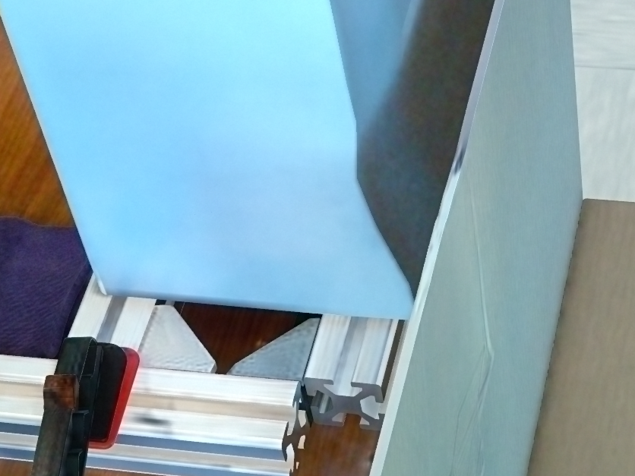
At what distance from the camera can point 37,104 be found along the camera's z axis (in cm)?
90.3

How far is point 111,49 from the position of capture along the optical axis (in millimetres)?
863

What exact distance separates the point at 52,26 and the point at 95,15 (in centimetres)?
2.3

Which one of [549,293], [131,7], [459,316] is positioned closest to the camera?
[131,7]

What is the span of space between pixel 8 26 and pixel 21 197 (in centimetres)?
26.7

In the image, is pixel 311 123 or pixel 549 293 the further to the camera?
pixel 549 293

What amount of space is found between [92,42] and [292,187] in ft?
0.38

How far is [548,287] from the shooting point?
45.35 inches

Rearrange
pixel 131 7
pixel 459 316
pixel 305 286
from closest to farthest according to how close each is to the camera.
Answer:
pixel 131 7, pixel 459 316, pixel 305 286

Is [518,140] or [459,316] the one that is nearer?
[459,316]

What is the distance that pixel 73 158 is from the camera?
0.93 m

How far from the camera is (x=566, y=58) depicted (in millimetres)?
1145

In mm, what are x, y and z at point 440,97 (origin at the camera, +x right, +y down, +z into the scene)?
(61, -69, 983)

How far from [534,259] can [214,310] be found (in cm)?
18.2

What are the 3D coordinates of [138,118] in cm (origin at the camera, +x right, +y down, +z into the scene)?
(-8.1, -5.4, 89.4)

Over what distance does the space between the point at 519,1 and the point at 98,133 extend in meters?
0.22

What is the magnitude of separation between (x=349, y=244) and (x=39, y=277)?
20.8 cm

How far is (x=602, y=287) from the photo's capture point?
1.21m

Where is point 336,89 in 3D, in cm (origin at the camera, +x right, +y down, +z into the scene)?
(0.8, -6.3, 85.1)

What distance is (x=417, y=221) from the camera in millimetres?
955

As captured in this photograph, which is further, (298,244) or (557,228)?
(557,228)

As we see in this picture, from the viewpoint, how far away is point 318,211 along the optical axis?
3.007 feet

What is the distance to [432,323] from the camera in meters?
0.84
